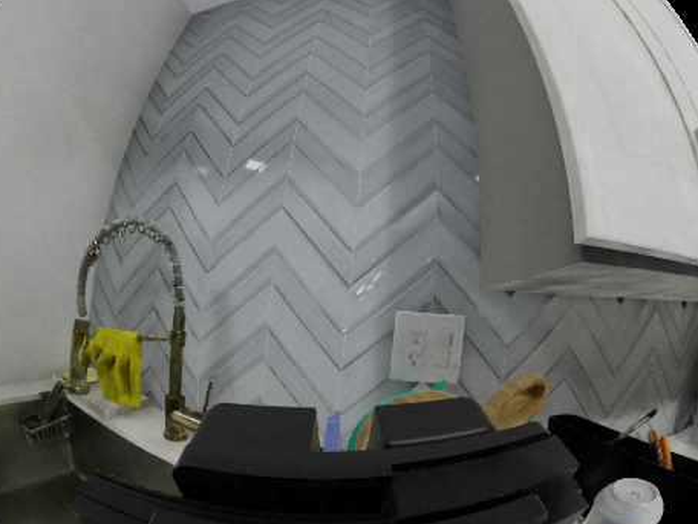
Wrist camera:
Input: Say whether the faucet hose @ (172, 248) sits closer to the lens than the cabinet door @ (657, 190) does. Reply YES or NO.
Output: NO
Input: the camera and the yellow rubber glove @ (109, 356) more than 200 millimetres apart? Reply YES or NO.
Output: YES
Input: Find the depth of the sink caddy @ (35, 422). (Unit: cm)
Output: about 31.6 centimetres
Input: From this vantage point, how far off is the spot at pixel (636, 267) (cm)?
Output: about 18.2 centimetres
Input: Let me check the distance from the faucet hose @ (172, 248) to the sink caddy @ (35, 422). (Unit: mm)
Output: about 564 millimetres
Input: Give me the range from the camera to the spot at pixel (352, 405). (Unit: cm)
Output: about 48.7 centimetres
